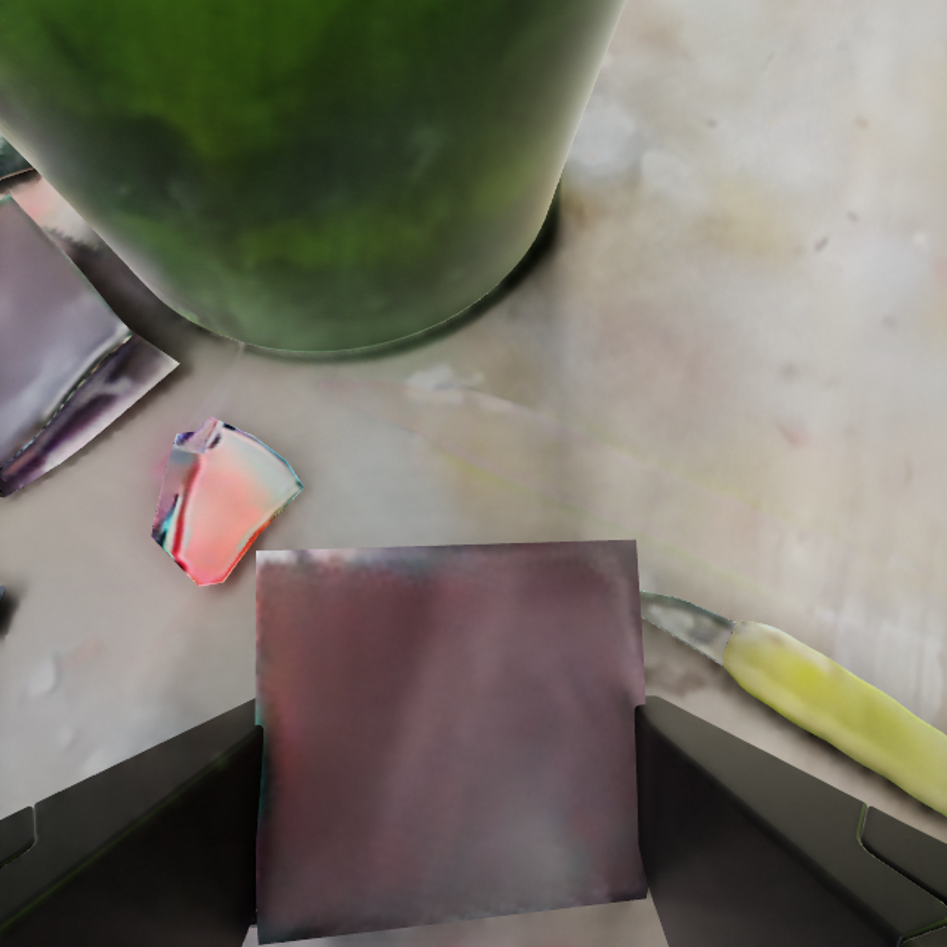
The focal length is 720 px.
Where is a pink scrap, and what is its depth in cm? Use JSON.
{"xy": [209, 465], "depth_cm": 15.5}
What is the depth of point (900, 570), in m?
0.152
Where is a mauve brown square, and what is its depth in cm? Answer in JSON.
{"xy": [428, 789], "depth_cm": 8.0}
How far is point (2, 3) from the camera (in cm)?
7.9
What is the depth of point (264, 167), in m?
0.104
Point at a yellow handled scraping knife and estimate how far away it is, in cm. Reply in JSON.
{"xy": [881, 747], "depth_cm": 13.3}
